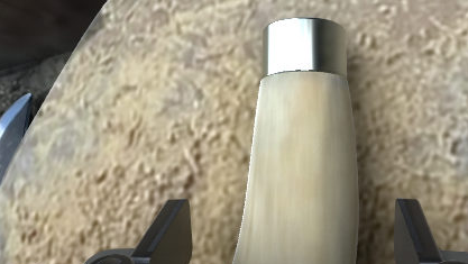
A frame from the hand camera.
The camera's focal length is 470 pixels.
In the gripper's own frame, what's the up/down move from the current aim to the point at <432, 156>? 0.6 inches up.
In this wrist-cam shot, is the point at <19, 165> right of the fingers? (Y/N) N.
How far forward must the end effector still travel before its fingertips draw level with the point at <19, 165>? 1.0 inches.
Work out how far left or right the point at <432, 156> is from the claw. 2.0 inches right.
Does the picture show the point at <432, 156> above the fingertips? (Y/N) Y.
